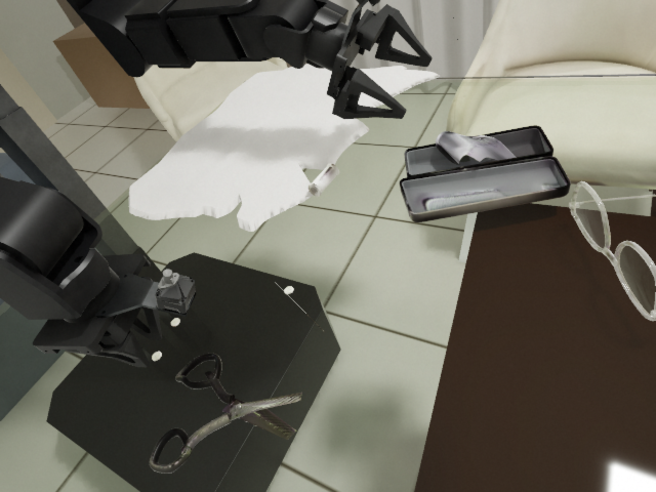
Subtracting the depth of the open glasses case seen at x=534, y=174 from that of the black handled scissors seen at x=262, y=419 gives -11.0 cm.
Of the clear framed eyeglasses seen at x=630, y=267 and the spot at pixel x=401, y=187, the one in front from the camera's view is the clear framed eyeglasses seen at x=630, y=267.
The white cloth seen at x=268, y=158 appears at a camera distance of 66.9 cm.
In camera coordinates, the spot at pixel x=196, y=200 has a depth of 64.4 cm.
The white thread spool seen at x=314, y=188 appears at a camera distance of 58.9 cm.
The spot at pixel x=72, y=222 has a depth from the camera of 33.7 cm.
